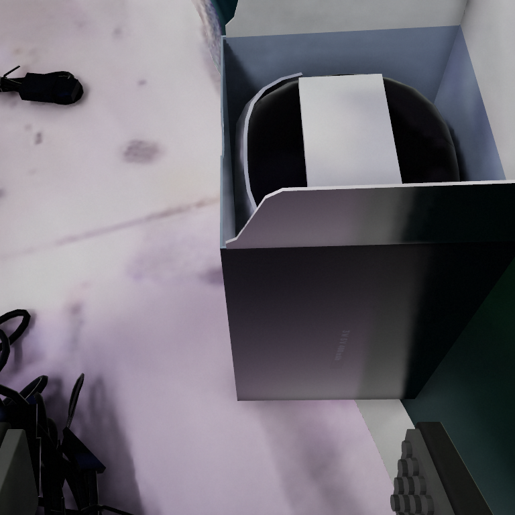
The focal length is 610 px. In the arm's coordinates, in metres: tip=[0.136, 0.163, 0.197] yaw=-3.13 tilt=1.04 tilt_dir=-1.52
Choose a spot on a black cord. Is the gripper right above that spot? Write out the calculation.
Black cord: pixel (52, 84)
Spot straight below the gripper: (234, 505)
Gap right in the picture: about -0.090 m
Gap up in the picture: about 0.207 m
Picture right, in the arm's axes = (cos(yaw), sin(yaw)) = (cos(-3.13), sin(-3.13)) = (-1.000, -0.012)
Picture up, in the arm's axes = (-sin(yaw), cos(yaw)) = (0.012, -1.000)
Move = gap right * picture right + gap up * picture up = -0.090 * (-1.000, -0.012) + 0.207 * (0.012, -1.000) = (0.092, -0.206) m
New position = tip + move = (0.136, 0.163) + (0.092, -0.206) = (0.228, -0.043) m
Distance to move = sqrt(0.092^2 + (-0.206)^2) = 0.226 m
Lined up (within 0.02 m)? 0.226 >= 0.02, so no
